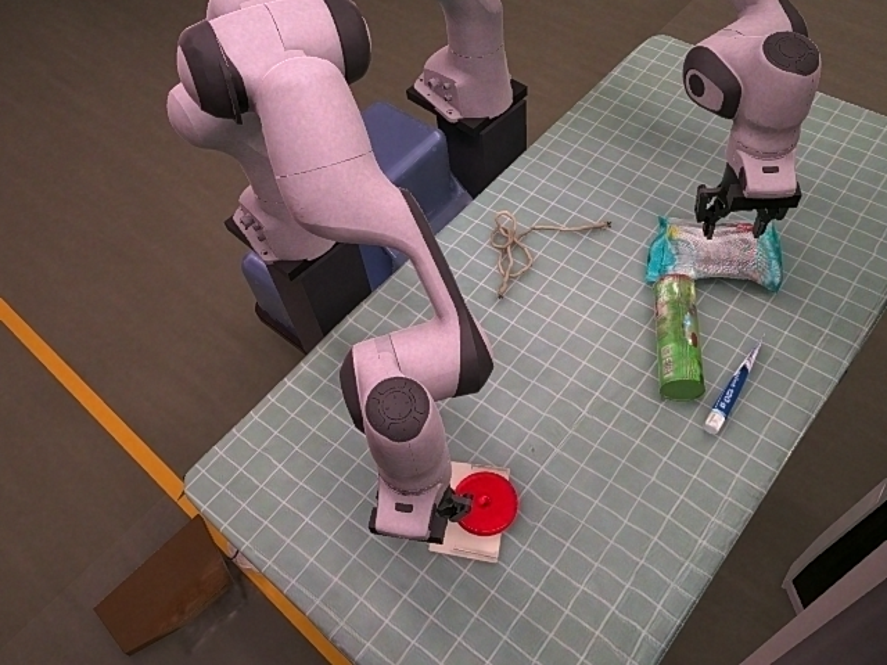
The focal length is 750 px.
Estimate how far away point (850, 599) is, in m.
0.253
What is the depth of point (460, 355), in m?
0.861
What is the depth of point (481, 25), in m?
1.403
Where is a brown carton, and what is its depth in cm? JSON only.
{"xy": [183, 560], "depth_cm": 184.3}
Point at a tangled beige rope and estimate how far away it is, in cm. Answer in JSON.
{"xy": [501, 290], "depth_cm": 130.9}
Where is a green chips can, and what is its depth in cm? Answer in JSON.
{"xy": [686, 366], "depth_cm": 113.0}
